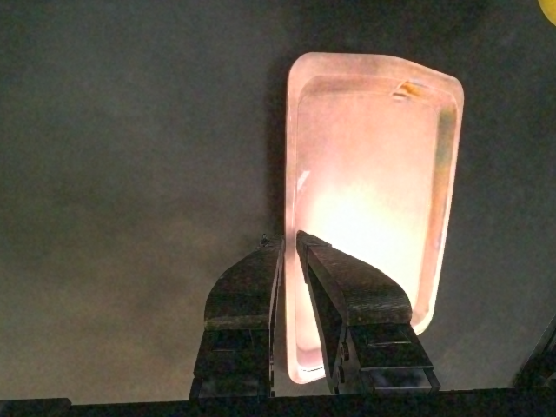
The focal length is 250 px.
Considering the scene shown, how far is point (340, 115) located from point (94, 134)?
13.6cm

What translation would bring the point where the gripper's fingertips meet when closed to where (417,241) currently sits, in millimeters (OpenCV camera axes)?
(114, 11, 61)

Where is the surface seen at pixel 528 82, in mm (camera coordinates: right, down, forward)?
(237, -119, 232)

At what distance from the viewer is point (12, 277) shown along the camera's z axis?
4.45 inches

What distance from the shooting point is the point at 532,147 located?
0.256 m

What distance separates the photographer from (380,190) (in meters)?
0.184

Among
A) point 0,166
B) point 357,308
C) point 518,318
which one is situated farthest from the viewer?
point 518,318

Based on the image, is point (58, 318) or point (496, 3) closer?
point (58, 318)

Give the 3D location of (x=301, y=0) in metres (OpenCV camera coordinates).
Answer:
(0.013, -0.117, 0.138)

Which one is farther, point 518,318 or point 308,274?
point 518,318

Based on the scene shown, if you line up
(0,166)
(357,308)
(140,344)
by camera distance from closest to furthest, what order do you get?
(357,308)
(0,166)
(140,344)

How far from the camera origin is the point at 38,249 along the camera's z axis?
11.5cm

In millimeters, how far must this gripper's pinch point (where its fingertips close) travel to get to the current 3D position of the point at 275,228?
13

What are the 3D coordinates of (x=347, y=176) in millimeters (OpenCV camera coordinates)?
(48, -22, 169)

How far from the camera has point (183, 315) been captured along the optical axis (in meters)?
0.148

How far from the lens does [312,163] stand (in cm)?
15.6

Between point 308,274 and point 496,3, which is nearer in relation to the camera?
point 308,274

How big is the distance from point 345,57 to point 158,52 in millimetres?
99

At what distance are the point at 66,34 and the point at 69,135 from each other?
0.042 m

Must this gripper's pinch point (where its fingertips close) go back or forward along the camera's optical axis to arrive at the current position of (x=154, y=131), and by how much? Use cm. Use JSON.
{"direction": "back", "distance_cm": 2.8}

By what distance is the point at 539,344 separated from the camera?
1.207 feet

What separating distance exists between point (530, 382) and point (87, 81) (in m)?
0.625

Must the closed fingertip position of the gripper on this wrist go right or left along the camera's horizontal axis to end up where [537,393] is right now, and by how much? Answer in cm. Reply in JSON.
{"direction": "right", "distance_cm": 5.6}

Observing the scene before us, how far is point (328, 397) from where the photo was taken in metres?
0.061

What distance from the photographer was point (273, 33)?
13.6cm

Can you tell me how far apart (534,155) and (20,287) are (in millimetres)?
430

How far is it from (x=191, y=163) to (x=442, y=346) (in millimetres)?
312
